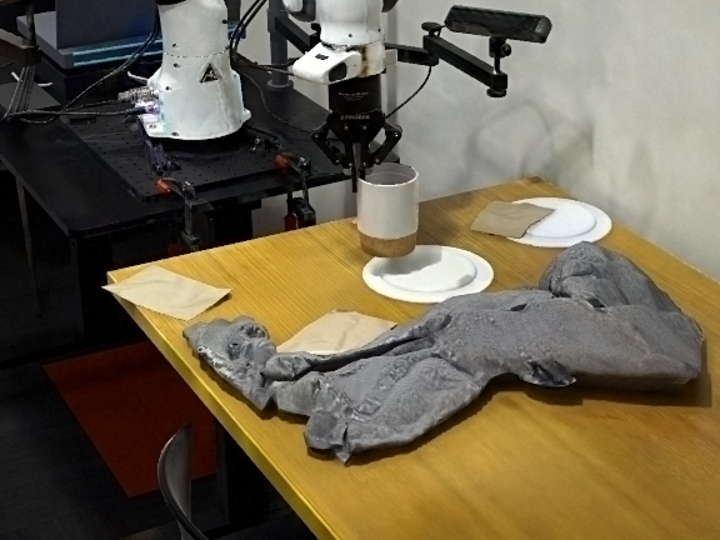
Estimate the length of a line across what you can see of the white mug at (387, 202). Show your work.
Actual span ~ 14.0 cm
Edges: (387, 162), (387, 257)
Span in pixels = 257 - 162 = 95 px
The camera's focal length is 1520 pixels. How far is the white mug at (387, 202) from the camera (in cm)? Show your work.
Distance from the camera = focal length * actual span / span in pixels = 1520 * 14.0 / 95 = 224.0 cm
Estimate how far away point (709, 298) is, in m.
2.136
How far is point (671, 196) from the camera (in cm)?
231.3
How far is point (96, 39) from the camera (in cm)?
292.6
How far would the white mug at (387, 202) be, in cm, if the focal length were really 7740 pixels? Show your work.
Distance from the camera = focal length * actual span / span in pixels = 7740 * 14.0 / 95 = 1140.6 cm
